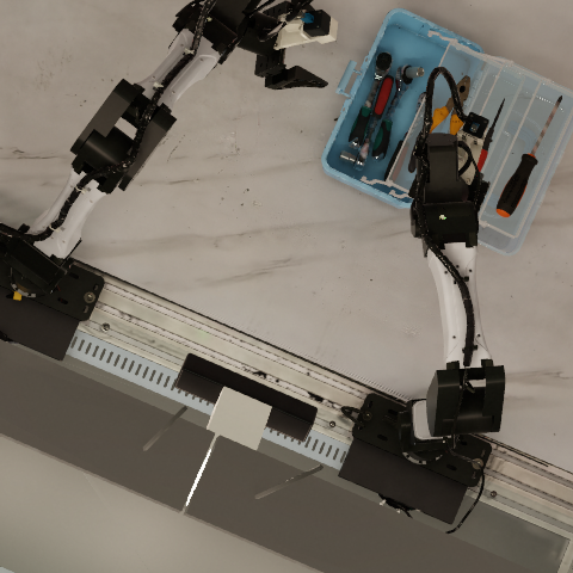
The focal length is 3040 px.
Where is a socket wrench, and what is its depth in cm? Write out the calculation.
Position in the image: (402, 69)
Opposite edges: (371, 155), (413, 67)
Size in pixels = √((413 − 371)² + (155 − 67)²) = 98 px
Actual size ≈ 14.4 cm
Distance from the camera = focal length × actual size / size in pixels = 3040 × 14.4 / 98 = 446.7 cm
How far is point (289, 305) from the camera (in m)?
4.44
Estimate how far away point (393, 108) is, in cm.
448.2
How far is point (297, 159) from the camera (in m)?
4.47
